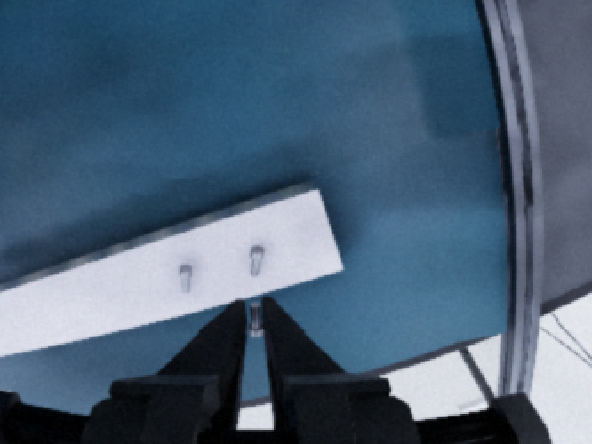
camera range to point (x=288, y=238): 19 centimetres
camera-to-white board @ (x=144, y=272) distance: 20 centimetres
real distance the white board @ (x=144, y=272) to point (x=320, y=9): 15 centimetres
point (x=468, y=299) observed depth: 23 centimetres
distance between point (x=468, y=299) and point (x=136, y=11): 24 centimetres
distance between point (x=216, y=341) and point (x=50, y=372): 20 centimetres
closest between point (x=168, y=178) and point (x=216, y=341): point (x=216, y=341)
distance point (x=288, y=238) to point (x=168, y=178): 7 centimetres
